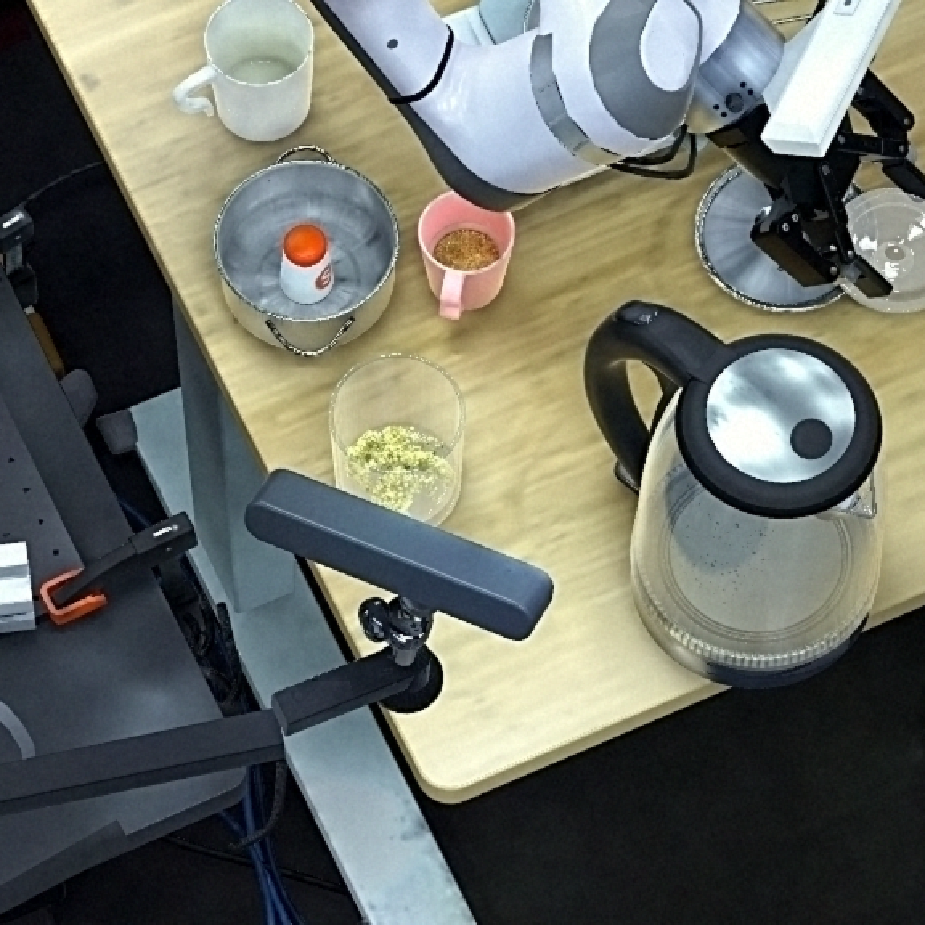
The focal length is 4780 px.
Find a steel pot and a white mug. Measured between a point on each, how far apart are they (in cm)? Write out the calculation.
Steel pot: at (249, 230), depth: about 318.2 cm
White mug: at (273, 89), depth: about 314.9 cm
Offset across the image: about 9.3 cm
Depth offset = 318.2 - 314.9 = 3.3 cm
Straight-line distance = sqrt(offset across the image^2 + depth offset^2) = sqrt(9.3^2 + 3.3^2) = 9.9 cm
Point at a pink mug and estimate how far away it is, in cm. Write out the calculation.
Pixel: (436, 214)
Edges: (420, 246), (505, 270)
Size in pixels = sqrt((505 - 420)^2 + (270 - 246)^2) = 88 px
True size: about 5.8 cm
Distance from the camera = focal length * true size / size in pixels = 4780 * 5.8 / 88 = 315.0 cm
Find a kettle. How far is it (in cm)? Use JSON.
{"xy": [750, 598], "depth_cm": 291.1}
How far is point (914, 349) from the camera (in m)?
3.128
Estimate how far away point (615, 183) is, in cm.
319.3
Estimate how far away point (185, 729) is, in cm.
274.7
